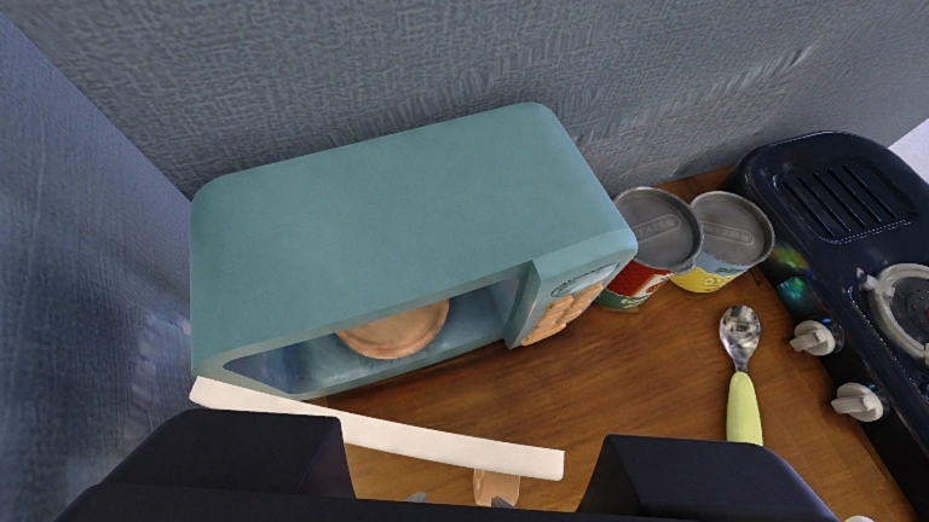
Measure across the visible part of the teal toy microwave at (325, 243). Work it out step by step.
Real size ≈ 23.1 cm
Endpoints: (192, 199), (567, 323)
Apparent size = √((567 − 192)² + (323 − 199)²) = 395 px
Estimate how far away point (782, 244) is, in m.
0.34
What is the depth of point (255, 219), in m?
0.20
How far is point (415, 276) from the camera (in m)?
0.19
